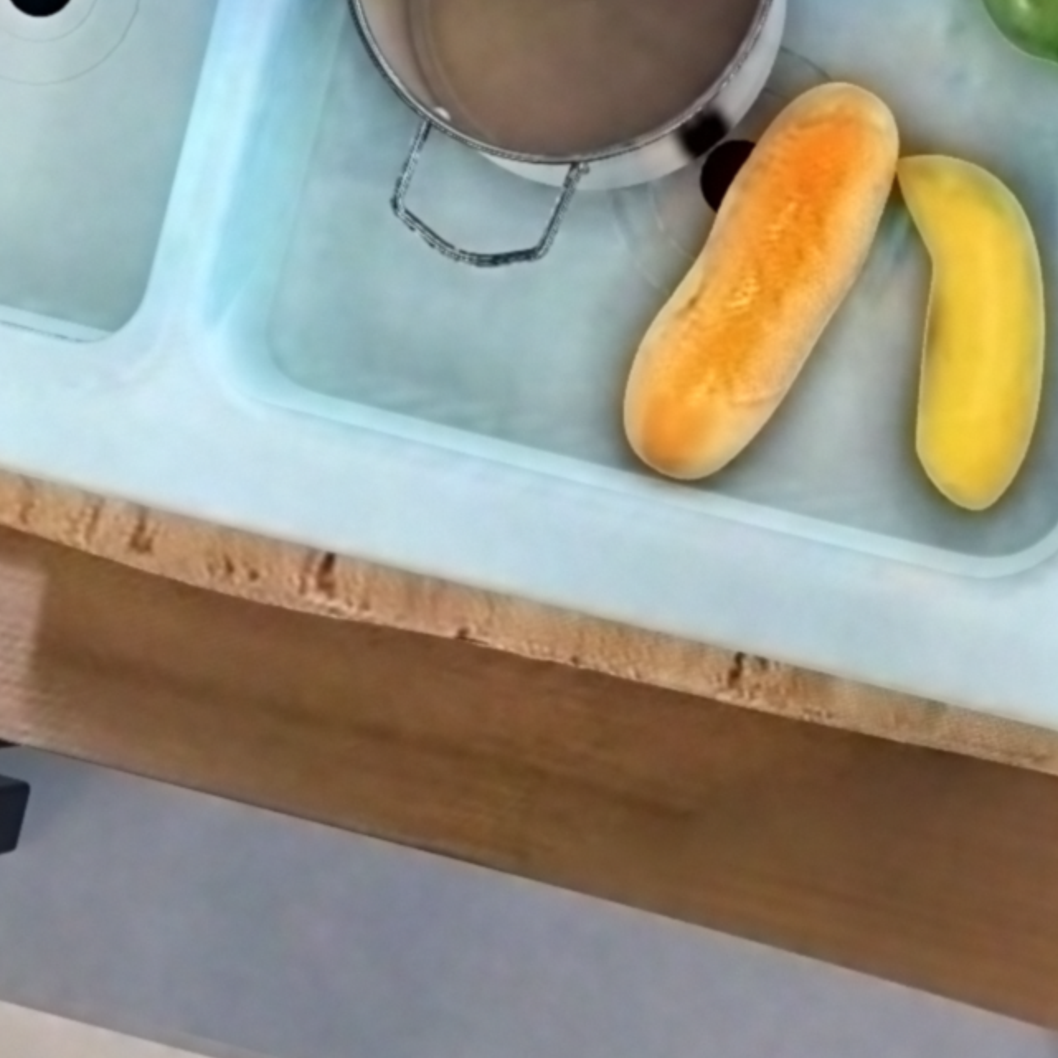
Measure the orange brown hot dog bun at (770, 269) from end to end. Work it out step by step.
Real size ≈ 9.8 cm
Edges: (657, 470), (871, 94)
Size in the image = sqrt((871 - 657)^2 + (470 - 94)^2) = 433 px
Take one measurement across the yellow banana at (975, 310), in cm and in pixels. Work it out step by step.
Real size ≈ 7.8 cm
Edges: (964, 161), (990, 506)
Size in the image = sqrt((990 - 964)^2 + (506 - 161)^2) = 346 px
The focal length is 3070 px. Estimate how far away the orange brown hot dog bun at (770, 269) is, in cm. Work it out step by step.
Depth = focal length * real size / size in the image = 3070 * 9.8 / 433 = 69.5 cm
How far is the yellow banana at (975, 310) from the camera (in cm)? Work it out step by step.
Depth = focal length * real size / size in the image = 3070 * 7.8 / 346 = 69.2 cm
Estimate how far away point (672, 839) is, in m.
0.753
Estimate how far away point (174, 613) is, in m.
0.766
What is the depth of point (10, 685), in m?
0.770
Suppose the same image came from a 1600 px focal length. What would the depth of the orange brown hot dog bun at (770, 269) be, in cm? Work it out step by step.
Depth = focal length * real size / size in the image = 1600 * 9.8 / 433 = 36.2 cm
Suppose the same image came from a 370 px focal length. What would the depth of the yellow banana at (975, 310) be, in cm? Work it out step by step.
Depth = focal length * real size / size in the image = 370 * 7.8 / 346 = 8.3 cm
